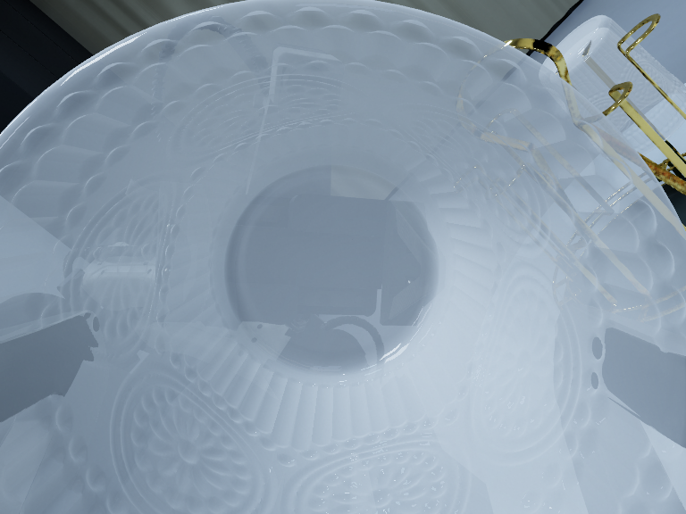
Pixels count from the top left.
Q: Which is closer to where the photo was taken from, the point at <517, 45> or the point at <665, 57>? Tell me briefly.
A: The point at <517, 45>.
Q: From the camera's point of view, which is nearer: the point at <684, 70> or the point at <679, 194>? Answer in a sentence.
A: I'd say the point at <679, 194>.
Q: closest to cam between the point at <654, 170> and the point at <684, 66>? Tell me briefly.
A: The point at <654, 170>, I think.
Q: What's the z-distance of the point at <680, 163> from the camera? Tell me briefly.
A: Roughly 34.0 centimetres.
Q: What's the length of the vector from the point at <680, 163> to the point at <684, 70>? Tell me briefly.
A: approx 141.6 centimetres
